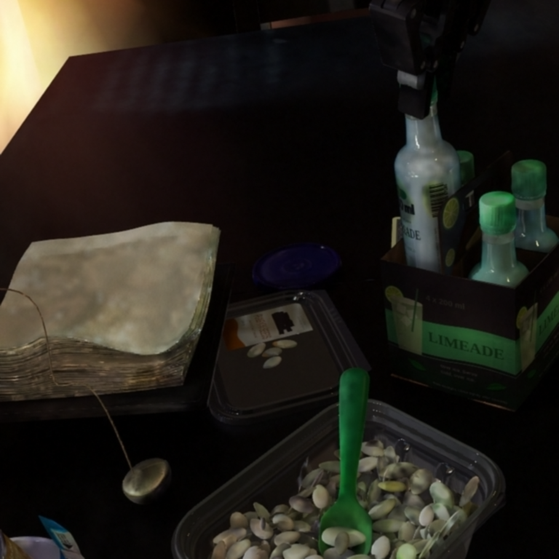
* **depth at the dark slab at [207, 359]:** 76 cm
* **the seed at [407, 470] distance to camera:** 61 cm
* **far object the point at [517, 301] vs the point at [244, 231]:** The point at [244, 231]
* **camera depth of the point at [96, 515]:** 68 cm
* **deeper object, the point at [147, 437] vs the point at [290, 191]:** The point at [290, 191]
